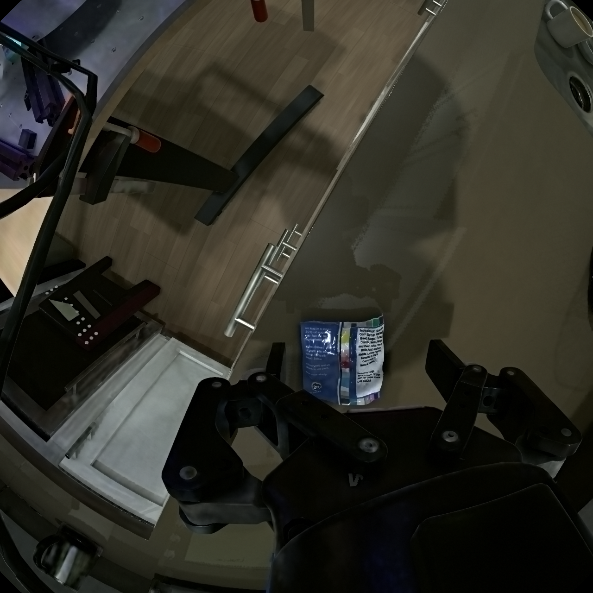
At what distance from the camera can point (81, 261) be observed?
113.0cm

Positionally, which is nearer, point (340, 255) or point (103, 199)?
point (340, 255)

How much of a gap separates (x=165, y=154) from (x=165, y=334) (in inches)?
39.95

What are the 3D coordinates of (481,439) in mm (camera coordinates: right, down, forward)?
(61, 47, 69)

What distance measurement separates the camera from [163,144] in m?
0.379

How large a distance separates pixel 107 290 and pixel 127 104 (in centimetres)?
86.9

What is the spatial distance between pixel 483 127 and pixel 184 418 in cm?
26.3

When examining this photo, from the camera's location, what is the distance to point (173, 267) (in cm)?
113.7

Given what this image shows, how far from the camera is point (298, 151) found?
0.983 metres

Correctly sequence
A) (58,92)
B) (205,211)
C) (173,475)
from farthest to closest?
(205,211) → (58,92) → (173,475)

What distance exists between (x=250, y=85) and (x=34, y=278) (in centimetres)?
120.9

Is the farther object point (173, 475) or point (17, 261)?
point (17, 261)

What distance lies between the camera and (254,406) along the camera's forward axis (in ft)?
0.359

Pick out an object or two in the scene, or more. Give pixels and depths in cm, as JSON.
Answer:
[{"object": "blue sachet", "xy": [329, 366], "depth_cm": 20.4}, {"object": "drawer handle", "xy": [242, 300], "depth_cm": 32.5}]

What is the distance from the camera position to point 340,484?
6.2 cm

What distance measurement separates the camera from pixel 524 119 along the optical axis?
14.6 cm

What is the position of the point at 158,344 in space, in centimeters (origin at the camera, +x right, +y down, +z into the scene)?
(-57.0, 19.8, 104.6)

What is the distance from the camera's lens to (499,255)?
18.4cm
